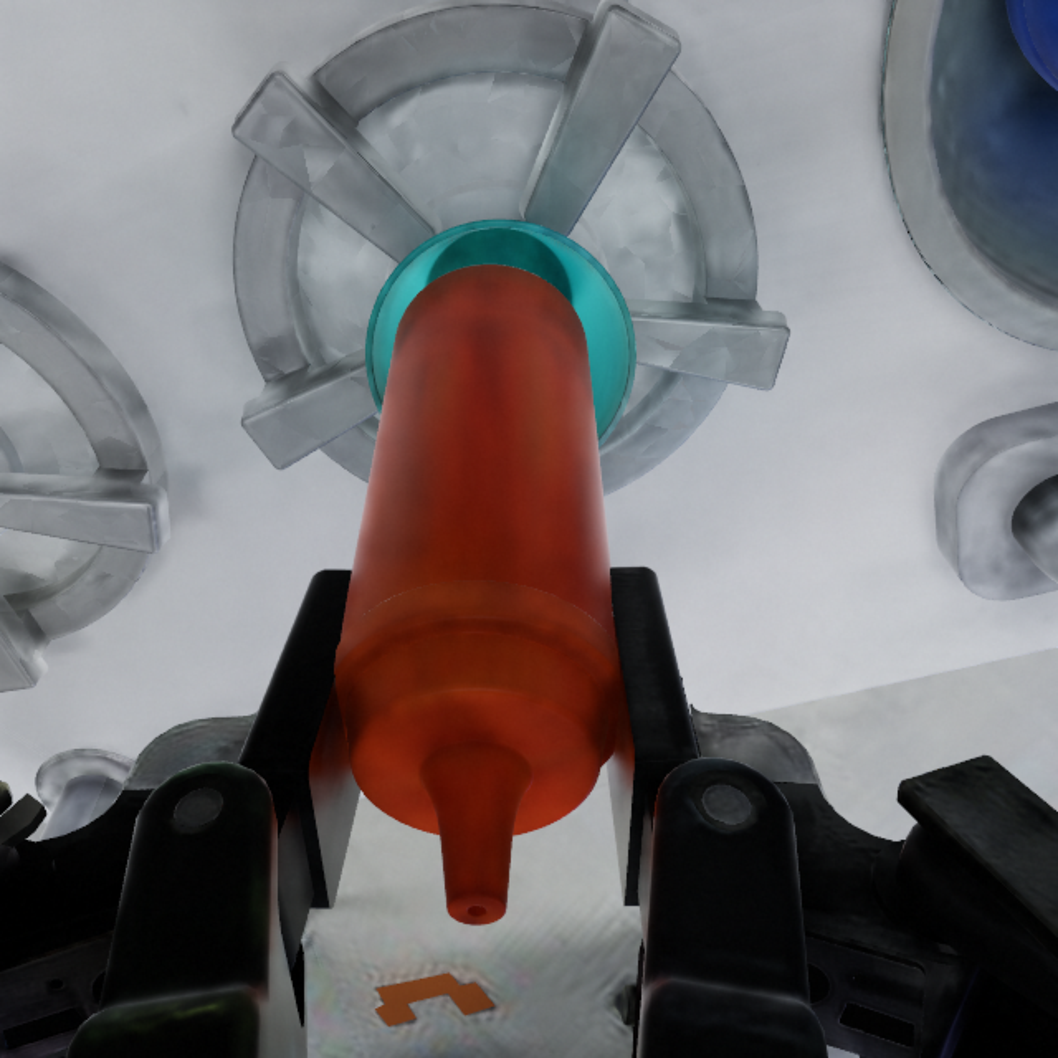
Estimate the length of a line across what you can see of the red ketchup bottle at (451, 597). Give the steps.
Physical span ≈ 3.1 cm
Endpoints: (345, 606), (609, 584)
Span in the image = √((609 − 345)² + (606 − 584)²) = 265 px
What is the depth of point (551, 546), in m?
0.108
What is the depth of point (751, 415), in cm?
26.7
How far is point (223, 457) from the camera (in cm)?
27.1
